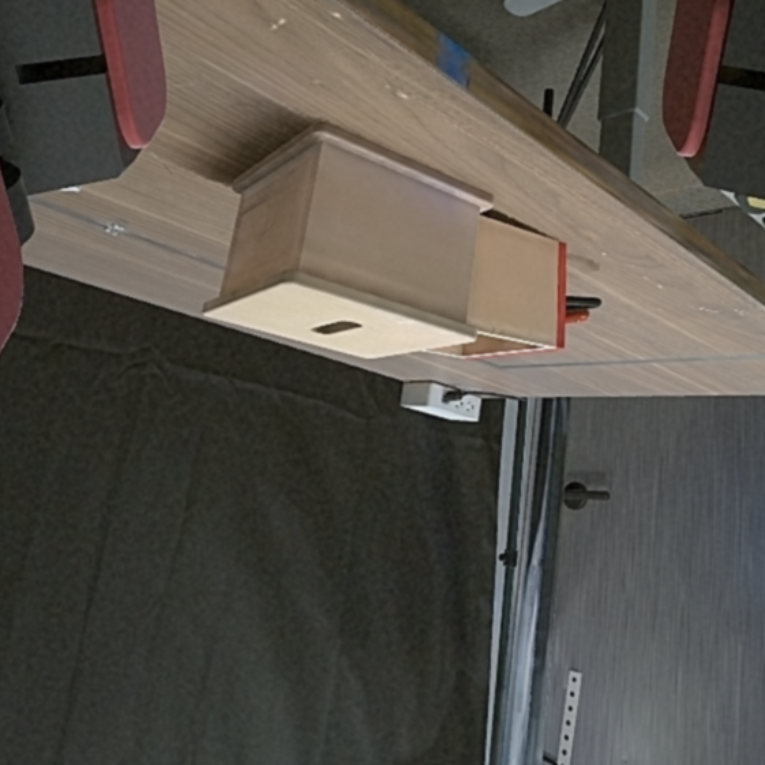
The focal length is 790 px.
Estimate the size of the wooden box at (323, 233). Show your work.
True size: about 18.7 cm
Opposite edges: (237, 211), (473, 273)
Size in pixels = sqrt((473 - 237)^2 + (273 - 211)^2) = 244 px
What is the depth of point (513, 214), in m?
0.616
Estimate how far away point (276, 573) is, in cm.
117.2
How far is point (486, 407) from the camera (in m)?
1.546
